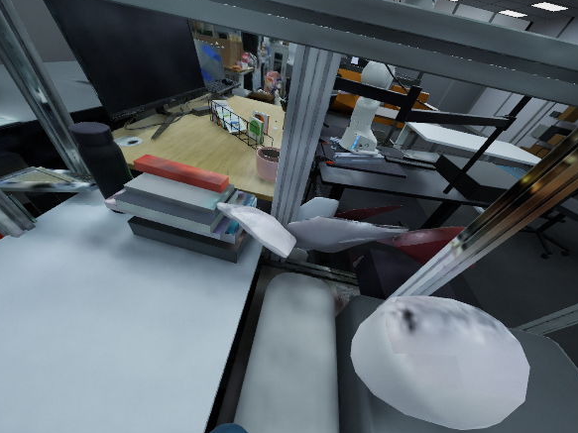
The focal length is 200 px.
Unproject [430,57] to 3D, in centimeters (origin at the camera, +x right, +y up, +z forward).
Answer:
(11.9, 13.3, 17.0)

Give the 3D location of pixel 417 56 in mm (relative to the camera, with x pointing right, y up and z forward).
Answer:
(109, 134, 171)

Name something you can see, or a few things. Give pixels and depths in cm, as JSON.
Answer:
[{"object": "book", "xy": [172, 167], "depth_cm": 47.4}]

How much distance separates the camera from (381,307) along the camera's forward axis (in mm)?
209

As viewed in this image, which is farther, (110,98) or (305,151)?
(110,98)

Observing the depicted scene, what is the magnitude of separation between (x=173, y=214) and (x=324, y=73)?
1.332 feet

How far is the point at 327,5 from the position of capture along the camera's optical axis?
16.0 cm

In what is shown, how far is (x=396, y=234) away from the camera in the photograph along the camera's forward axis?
0.439 m

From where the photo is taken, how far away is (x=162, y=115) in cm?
102.9

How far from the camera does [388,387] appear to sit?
0.613 feet

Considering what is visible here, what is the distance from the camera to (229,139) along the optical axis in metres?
0.961

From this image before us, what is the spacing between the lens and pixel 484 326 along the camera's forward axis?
0.558 feet

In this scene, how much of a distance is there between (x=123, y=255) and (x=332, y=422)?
1.818ft

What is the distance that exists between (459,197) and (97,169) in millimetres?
1457

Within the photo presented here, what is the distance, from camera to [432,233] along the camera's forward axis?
0.387 meters

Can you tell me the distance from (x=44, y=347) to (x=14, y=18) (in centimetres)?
62.3

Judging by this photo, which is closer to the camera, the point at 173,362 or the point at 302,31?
the point at 302,31

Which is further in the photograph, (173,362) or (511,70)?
(173,362)
